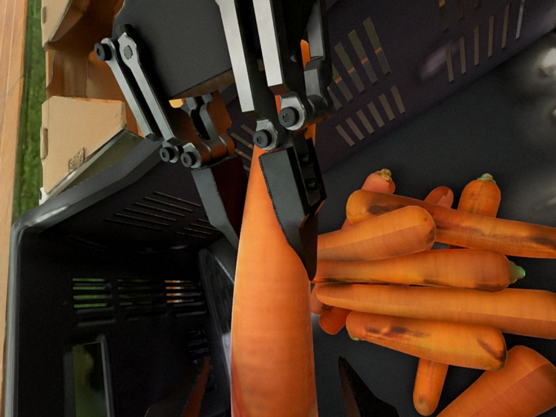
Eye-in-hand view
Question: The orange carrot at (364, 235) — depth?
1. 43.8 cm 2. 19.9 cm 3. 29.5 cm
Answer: 3.

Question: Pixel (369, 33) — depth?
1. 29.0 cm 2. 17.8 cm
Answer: 1.

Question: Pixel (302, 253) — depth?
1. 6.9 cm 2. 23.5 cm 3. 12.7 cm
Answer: 3.

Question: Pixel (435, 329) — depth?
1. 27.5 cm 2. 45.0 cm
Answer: 1.

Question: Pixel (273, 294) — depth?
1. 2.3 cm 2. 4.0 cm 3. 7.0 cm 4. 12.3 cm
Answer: 4.

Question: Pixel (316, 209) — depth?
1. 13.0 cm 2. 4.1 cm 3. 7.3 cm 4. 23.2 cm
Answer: 1.

